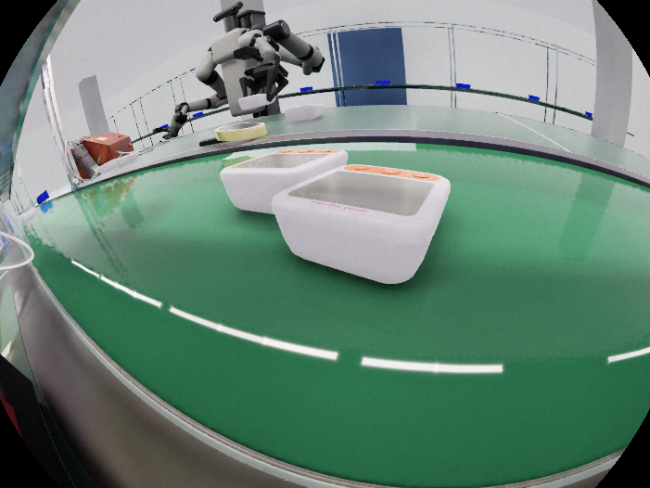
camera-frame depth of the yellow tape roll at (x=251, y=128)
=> Around 34.7cm.
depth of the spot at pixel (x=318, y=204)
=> Around 9.3cm.
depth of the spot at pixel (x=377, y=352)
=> Around 7.5cm.
